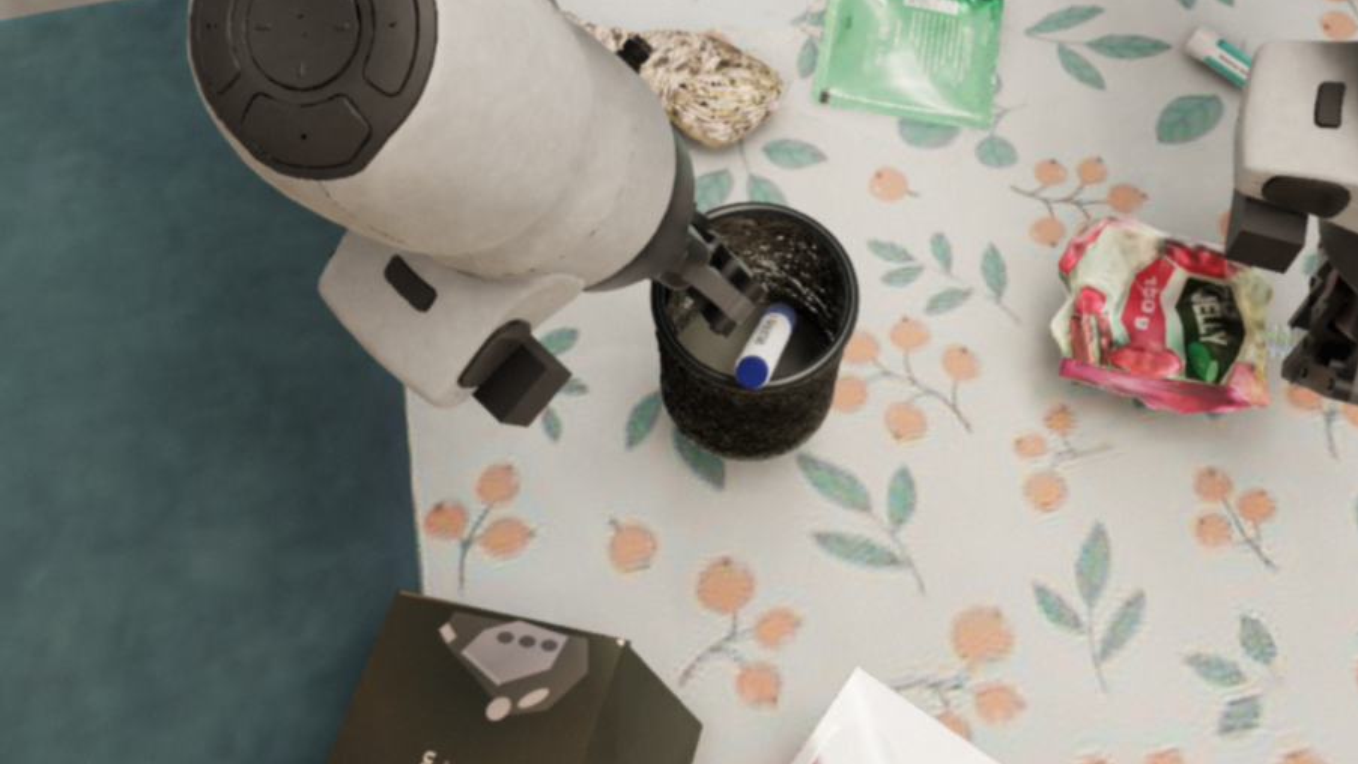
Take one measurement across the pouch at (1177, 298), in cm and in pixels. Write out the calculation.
Physical size ~ 8.4 cm
Opposite edges: (1147, 404), (1194, 240)
Size in pixels = sqrt((1194 - 1147)**2 + (404 - 240)**2) = 171 px
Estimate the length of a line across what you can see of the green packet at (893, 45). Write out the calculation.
Physical size ~ 10.0 cm
Opposite edges: (821, 33), (996, 64)
Size in pixels = sqrt((996 - 821)**2 + (64 - 33)**2) = 178 px
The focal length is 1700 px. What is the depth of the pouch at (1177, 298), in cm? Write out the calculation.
Distance = focal length * physical size / size in pixels = 1700 * 8.4 / 171 = 83.5 cm
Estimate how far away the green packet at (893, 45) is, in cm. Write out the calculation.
Distance = focal length * physical size / size in pixels = 1700 * 10.0 / 178 = 95.5 cm
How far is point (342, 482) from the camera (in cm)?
82.9
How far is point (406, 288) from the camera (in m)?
0.561
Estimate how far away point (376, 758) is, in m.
0.682
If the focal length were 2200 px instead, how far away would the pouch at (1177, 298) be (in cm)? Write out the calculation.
Distance = focal length * physical size / size in pixels = 2200 * 8.4 / 171 = 108.1 cm
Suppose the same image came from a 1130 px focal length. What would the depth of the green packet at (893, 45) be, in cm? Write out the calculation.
Distance = focal length * physical size / size in pixels = 1130 * 10.0 / 178 = 63.5 cm
